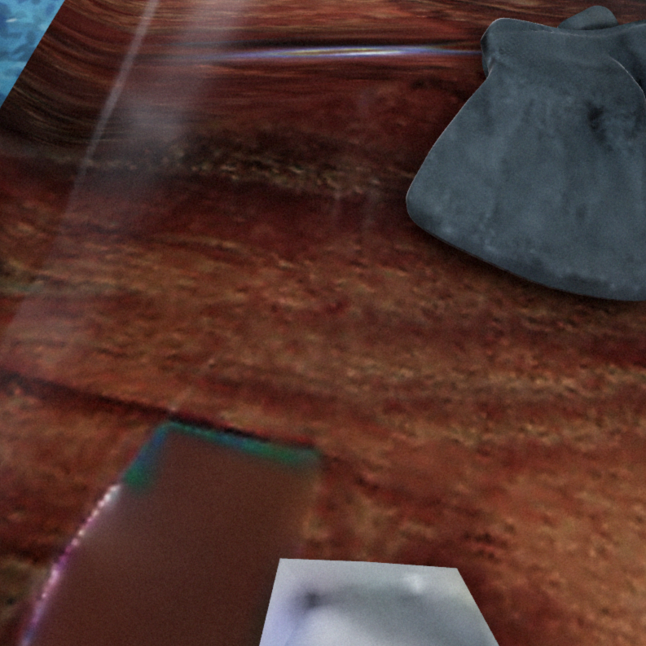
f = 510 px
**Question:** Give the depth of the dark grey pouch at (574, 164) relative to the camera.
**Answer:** About 243 mm.

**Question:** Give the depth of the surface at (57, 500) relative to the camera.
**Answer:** About 215 mm.

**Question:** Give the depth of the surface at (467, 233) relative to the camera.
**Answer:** About 232 mm.

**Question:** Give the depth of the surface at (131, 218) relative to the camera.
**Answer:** About 271 mm.

